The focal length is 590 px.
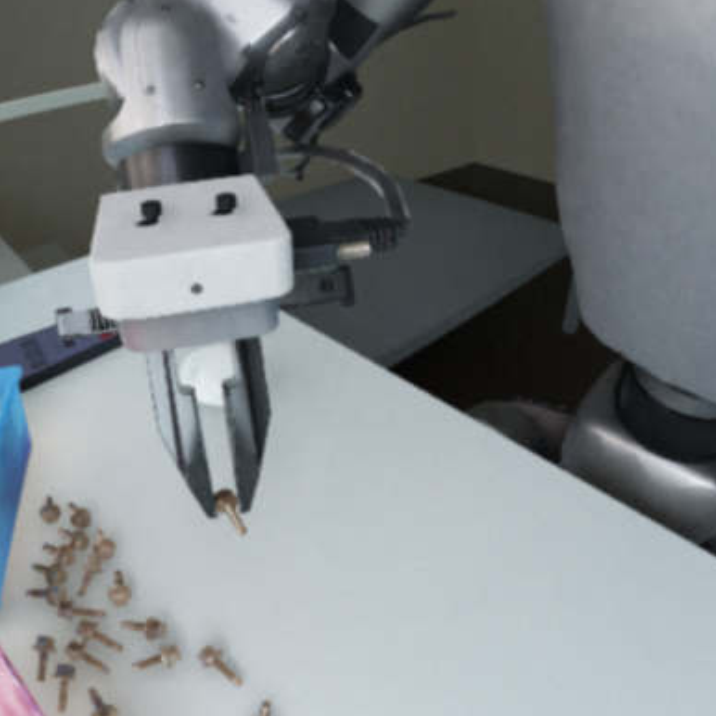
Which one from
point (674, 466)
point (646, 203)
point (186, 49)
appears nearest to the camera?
point (186, 49)

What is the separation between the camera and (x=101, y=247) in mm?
129

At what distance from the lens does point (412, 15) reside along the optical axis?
29.8 cm

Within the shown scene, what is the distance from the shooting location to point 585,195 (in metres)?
0.273

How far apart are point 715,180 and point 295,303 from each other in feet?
0.585

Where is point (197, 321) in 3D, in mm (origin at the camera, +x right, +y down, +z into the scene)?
(-39, -9, 141)

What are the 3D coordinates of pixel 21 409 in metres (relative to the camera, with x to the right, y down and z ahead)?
(-0.187, 0.033, 0.293)

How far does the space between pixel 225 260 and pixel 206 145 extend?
8.4cm

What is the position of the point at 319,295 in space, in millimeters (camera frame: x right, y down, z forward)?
(-14, -22, 211)

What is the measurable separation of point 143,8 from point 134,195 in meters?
0.080

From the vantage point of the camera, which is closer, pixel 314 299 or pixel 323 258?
pixel 323 258

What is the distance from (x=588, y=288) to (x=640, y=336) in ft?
0.129

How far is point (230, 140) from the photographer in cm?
19.8

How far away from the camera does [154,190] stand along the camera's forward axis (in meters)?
0.165

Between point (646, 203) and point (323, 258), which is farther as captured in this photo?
point (646, 203)

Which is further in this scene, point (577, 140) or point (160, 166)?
point (577, 140)

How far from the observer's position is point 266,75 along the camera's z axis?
0.734 ft

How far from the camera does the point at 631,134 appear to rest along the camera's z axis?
0.225 meters

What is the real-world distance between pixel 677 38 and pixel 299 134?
0.756 feet

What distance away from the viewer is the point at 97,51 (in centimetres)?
17.9

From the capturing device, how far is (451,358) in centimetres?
174.7

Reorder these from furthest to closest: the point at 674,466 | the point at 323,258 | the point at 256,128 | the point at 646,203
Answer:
the point at 674,466, the point at 646,203, the point at 256,128, the point at 323,258
